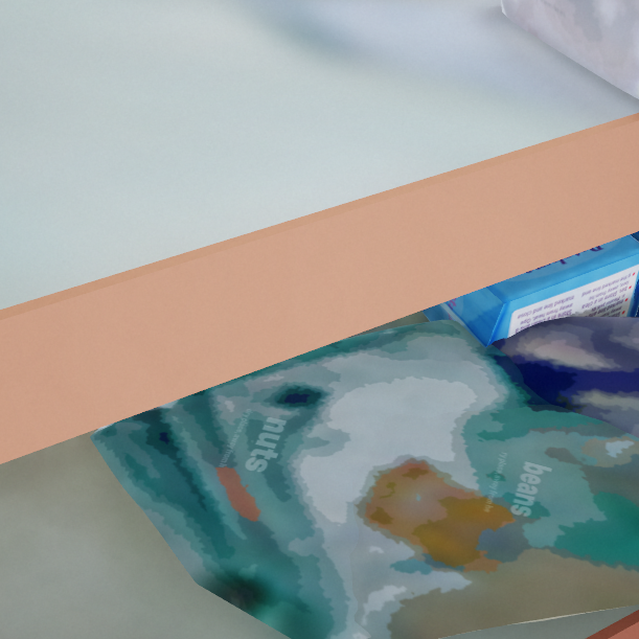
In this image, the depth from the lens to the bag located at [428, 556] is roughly 58 centimetres.
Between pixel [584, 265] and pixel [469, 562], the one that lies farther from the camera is pixel [584, 265].
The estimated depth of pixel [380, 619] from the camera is 55 centimetres.
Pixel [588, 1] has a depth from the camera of 38 centimetres.
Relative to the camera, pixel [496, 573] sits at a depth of 57 centimetres.
